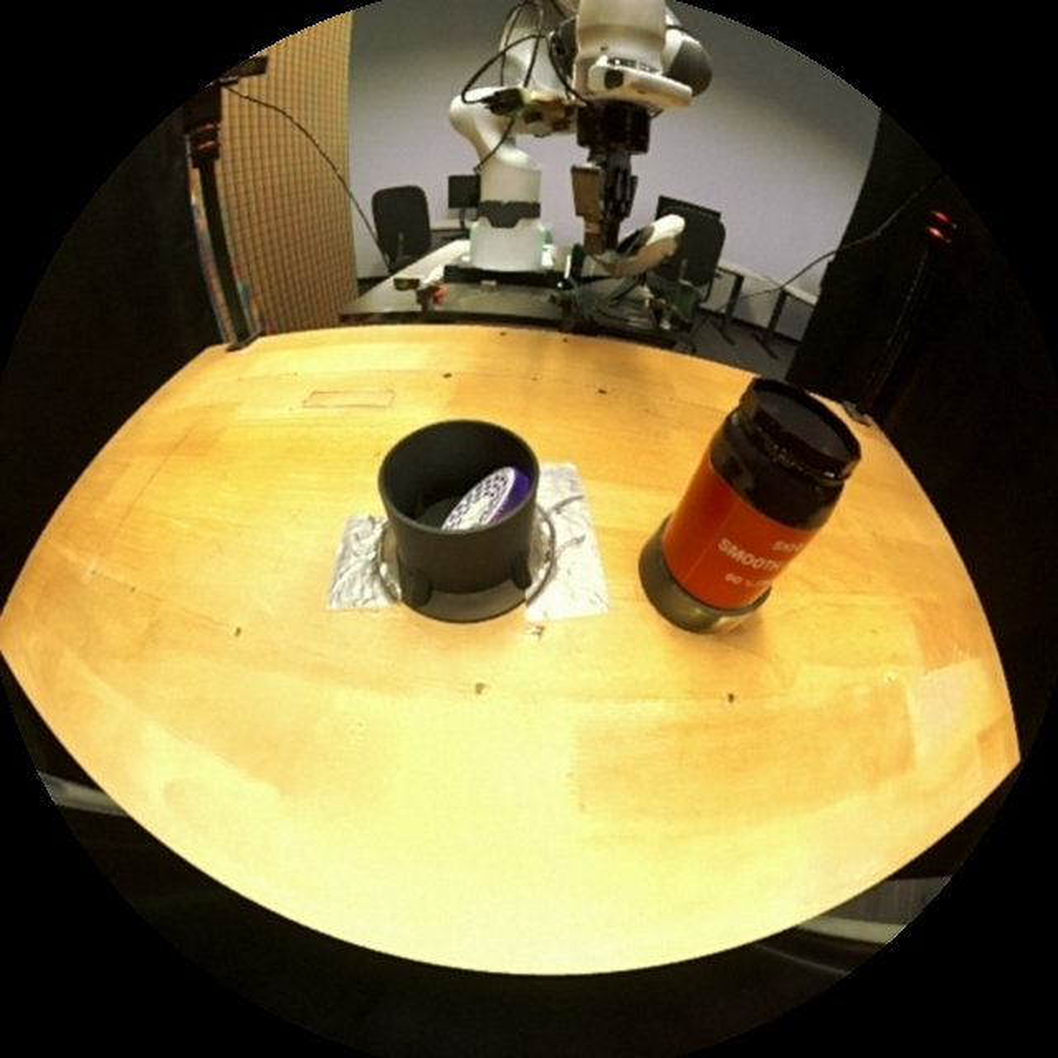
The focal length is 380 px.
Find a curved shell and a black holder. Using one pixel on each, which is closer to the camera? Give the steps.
Curved shell: at (645, 253), depth ≈ 49.2 cm
Black holder: at (430, 569), depth ≈ 18.1 cm
Comparison: 18.1 < 49.2
Answer: black holder
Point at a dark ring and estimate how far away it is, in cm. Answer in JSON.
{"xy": [663, 590], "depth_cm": 20.2}
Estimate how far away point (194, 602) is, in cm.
18.2
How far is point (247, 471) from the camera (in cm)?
26.1
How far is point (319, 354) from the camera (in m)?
0.400
